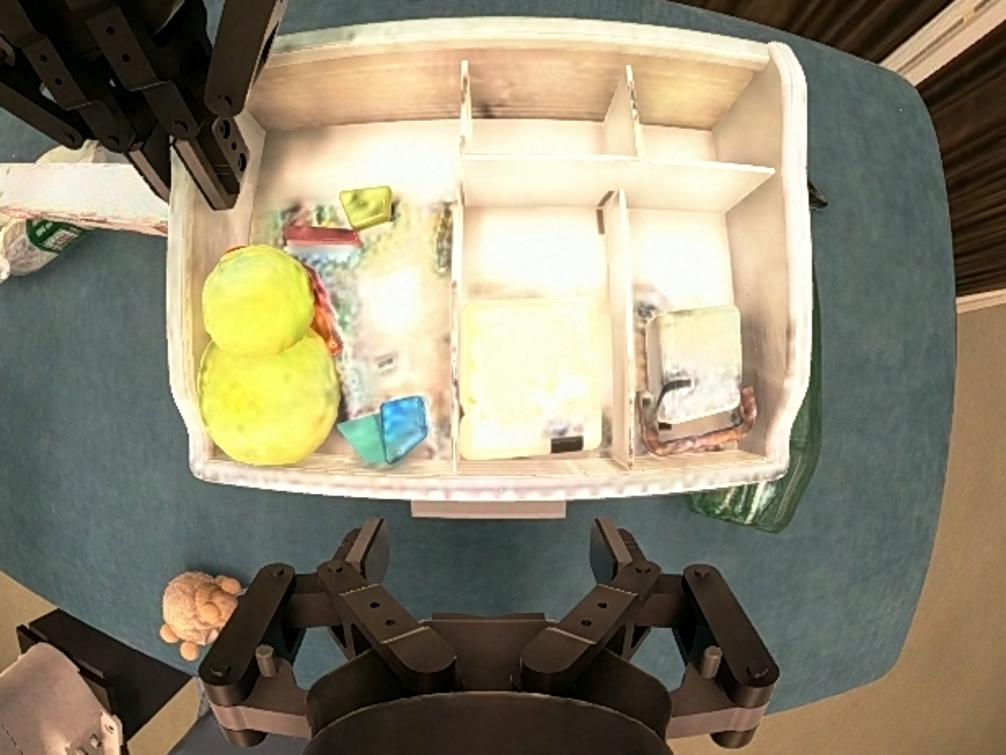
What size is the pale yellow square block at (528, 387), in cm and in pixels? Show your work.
True span ≈ 5.1 cm
Opposite edges: (525, 298), (531, 454)
Span in pixels = √((531 − 525)² + (454 − 298)²) = 156 px
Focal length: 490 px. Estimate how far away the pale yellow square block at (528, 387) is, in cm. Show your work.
Distance = focal length × true span ÷ span in pixels = 490 × 5.1 ÷ 156 = 16.0 cm
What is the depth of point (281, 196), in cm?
18.7
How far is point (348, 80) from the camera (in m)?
0.16
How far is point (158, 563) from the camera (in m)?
0.35
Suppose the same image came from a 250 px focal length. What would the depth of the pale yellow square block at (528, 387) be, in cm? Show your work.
Distance = focal length × true span ÷ span in pixels = 250 × 5.1 ÷ 156 = 8.2 cm
